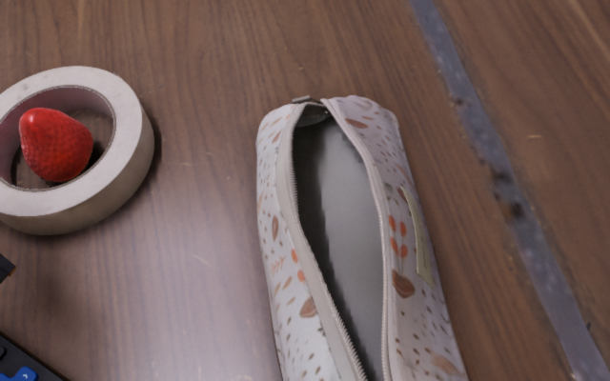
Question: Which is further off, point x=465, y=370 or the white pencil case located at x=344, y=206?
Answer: The white pencil case located at x=344, y=206.

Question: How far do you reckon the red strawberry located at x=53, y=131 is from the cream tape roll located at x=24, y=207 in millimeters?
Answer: Approximately 47 mm.

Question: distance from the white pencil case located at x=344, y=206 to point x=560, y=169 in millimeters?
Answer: Approximately 129 mm.

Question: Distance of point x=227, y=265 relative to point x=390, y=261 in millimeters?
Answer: Approximately 103 mm.

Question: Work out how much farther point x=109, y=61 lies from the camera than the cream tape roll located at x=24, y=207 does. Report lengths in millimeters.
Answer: Approximately 88 mm.

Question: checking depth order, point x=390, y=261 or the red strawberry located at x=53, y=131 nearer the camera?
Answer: Point x=390, y=261.

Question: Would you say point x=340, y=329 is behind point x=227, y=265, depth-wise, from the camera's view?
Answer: No.

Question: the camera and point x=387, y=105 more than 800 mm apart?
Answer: No.

